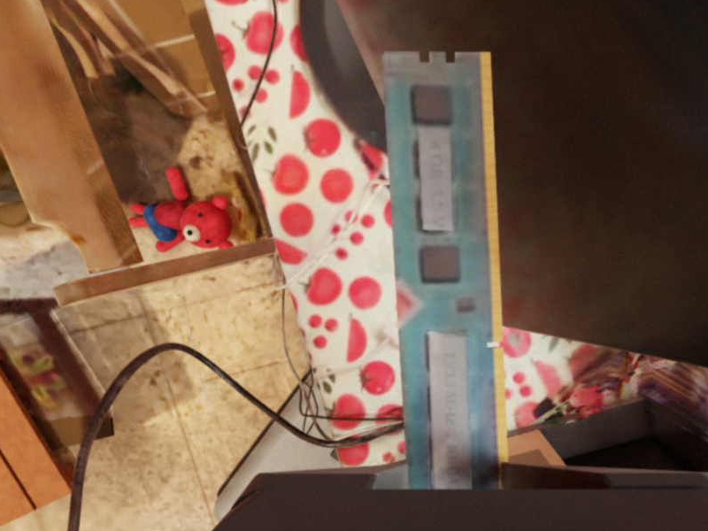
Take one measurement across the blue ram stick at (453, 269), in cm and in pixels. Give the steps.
True size ≈ 2.9 cm
Edge pixels: (394, 272), (499, 267)
Size in pixels = √((499 − 394)² + (272 − 267)²) = 105 px
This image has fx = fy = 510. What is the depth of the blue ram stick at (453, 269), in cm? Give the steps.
Distance = focal length × true size ÷ size in pixels = 510 × 2.9 ÷ 105 = 14.1 cm
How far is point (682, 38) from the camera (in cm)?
10.5
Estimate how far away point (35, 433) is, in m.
1.208
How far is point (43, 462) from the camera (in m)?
1.217
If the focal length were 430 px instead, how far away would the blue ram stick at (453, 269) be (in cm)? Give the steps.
Distance = focal length × true size ÷ size in pixels = 430 × 2.9 ÷ 105 = 11.9 cm
